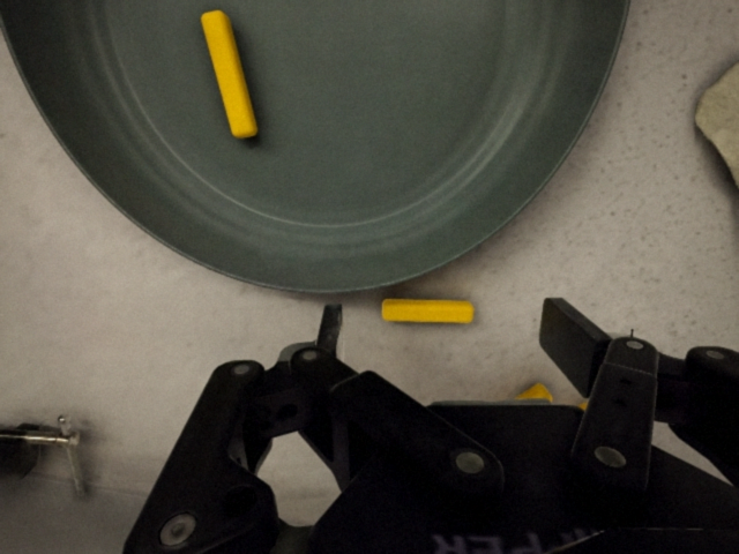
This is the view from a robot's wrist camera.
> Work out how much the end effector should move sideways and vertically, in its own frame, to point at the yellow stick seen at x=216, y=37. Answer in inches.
left by 3.8 in / up by 4.4 in
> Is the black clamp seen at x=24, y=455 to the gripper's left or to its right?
left
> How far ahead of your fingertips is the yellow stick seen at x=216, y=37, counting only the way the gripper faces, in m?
0.046 m
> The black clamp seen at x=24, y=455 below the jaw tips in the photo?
yes
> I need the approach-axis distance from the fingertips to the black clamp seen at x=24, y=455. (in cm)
4.4 cm
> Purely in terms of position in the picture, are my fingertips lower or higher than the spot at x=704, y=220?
lower
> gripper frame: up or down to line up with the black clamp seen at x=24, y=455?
down
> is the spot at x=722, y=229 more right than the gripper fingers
yes
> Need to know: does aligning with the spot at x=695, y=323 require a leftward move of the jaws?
no
